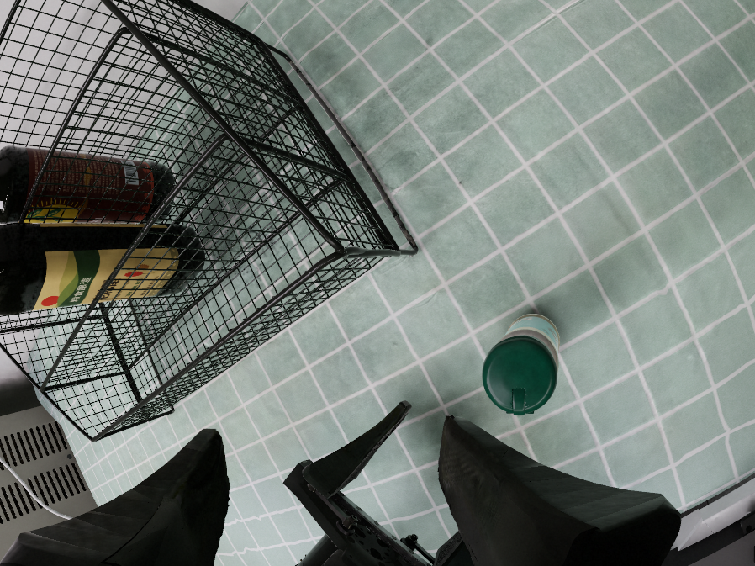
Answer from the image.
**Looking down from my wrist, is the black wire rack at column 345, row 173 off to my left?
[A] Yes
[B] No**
B

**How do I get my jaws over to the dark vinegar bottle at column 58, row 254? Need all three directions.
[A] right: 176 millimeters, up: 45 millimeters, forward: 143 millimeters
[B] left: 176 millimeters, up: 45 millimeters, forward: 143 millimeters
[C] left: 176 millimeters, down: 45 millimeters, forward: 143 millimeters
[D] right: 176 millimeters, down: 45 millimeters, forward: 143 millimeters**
B

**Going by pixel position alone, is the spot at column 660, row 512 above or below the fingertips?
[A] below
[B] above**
A

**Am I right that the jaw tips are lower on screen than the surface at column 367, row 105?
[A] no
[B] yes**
B

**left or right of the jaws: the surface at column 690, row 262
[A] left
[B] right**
B

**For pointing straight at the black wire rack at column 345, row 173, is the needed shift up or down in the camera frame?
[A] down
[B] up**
B

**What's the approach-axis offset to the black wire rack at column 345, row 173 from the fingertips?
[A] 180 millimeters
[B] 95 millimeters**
A

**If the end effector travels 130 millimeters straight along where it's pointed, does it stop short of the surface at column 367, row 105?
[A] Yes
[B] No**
A

